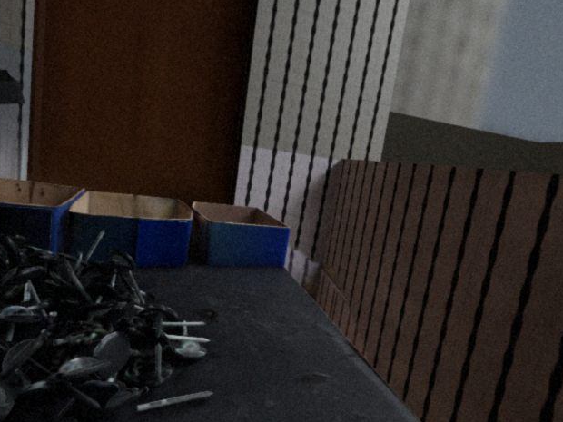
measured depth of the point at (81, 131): 1451 mm
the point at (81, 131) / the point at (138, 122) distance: 218 mm
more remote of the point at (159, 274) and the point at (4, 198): the point at (4, 198)
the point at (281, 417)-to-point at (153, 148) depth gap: 1282 mm
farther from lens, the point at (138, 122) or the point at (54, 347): the point at (138, 122)
